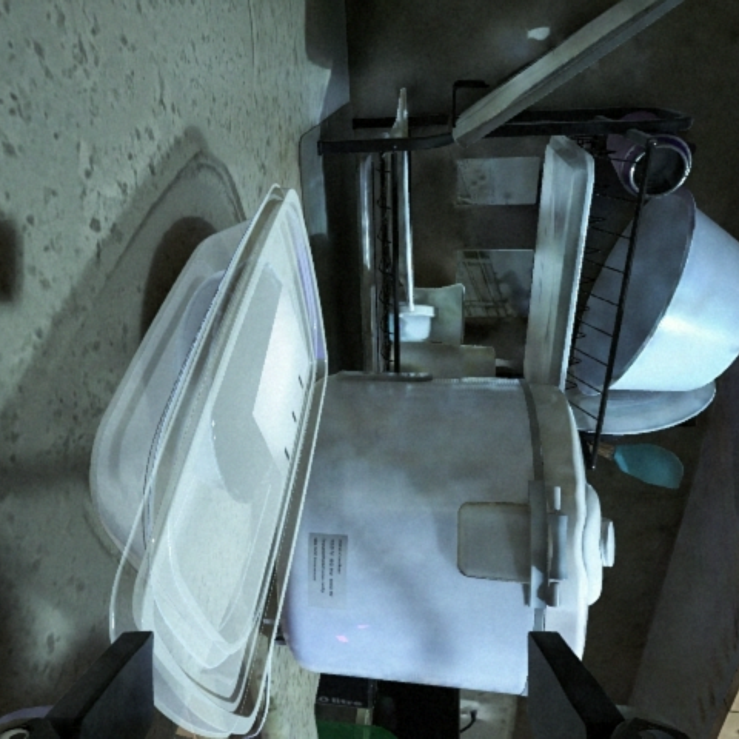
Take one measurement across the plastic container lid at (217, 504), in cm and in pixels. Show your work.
Actual span ≈ 22.5 cm
Edges: (170, 718), (288, 188)
Span in pixels = sqrt((288 - 170)^2 + (718 - 188)^2) = 543 px
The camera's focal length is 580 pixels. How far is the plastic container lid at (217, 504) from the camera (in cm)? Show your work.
Distance from the camera = focal length * actual span / span in pixels = 580 * 22.5 / 543 = 24.0 cm
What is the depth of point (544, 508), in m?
0.390
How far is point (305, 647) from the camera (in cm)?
43.4
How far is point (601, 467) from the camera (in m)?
1.051
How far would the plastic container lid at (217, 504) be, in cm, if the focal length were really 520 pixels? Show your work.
Distance from the camera = focal length * actual span / span in pixels = 520 * 22.5 / 543 = 21.5 cm
